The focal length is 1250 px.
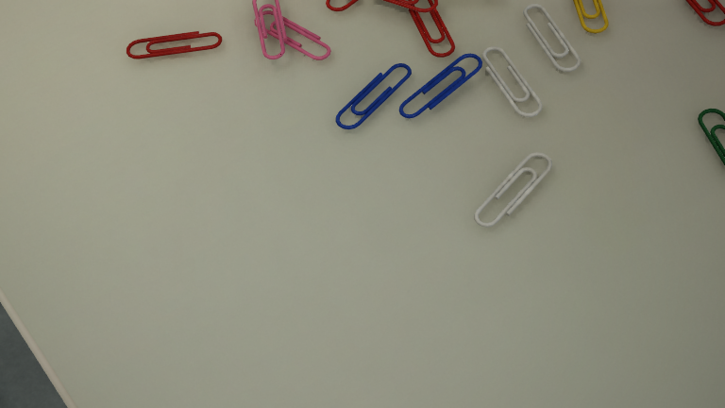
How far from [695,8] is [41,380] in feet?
3.453

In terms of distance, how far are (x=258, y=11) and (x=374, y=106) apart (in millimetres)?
49

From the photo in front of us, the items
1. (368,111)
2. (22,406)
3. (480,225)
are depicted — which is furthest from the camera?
(22,406)

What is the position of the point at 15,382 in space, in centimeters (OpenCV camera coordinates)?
(-35.5, 18.3, 127.9)

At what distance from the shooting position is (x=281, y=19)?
0.349 meters

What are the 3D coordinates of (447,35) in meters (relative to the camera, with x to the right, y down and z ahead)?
(0.023, -0.046, 0.343)

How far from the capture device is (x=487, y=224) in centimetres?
30.3

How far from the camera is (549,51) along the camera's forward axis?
0.336 m

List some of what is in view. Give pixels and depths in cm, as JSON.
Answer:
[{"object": "green paper clip", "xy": [719, 151], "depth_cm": 31.0}, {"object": "pink paper clip", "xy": [261, 25], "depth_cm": 34.9}, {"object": "blue paper clip", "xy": [367, 87], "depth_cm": 33.4}, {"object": "white paper clip", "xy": [512, 179], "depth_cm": 31.1}]

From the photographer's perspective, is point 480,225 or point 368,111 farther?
point 368,111

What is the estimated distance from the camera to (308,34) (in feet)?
1.143

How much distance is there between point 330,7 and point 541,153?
80 millimetres

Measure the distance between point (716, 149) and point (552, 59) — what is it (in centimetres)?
5.0

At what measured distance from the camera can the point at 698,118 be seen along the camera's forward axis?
31.7cm

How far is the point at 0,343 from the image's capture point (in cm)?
131.0

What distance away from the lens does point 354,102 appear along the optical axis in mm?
331

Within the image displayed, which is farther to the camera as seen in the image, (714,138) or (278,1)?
(278,1)

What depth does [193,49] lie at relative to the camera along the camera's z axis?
0.349 metres
